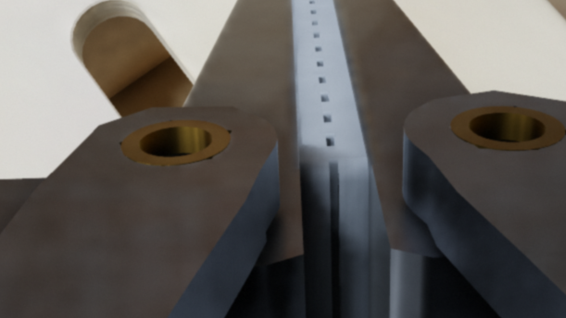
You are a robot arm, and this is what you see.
**Question:** Tell me how far into the scene the spot at pixel <65, 109> sits, measured from the camera. I need it in inches. Just the number.
**Answer:** 6.6

**Question:** Tell me how far into the scene the spot at pixel <560, 76> sits, measured from the camera. I need it in inches. Just the number.
**Answer:** 6.6

**Question:** Tell me how far into the scene the spot at pixel <333, 290> sits, measured from the camera. I need it in inches. Just the number.
**Answer:** 2.4

**Question:** Tell me how far into the scene the spot at pixel <121, 48> sits, measured from the camera. I need it in inches. Just the number.
**Answer:** 9.7

**Question:** Tell me how far into the scene the spot at pixel <519, 35> sits, measured from the camera. I need it in inches. Just the number.
**Answer:** 6.7

**Question:** Tell me how far into the scene the spot at pixel <546, 15> sits, measured from the camera. I need it in inches. Just the number.
**Answer:** 6.7

**Question:** If I'm looking through this camera, how far away is the spot at pixel <28, 56> in inches? Just the number.
**Answer:** 6.7

**Question:** How far does the spot at pixel <65, 109> sit from the spot at pixel <333, 290> in inches? Just the number.
**Answer:** 4.6

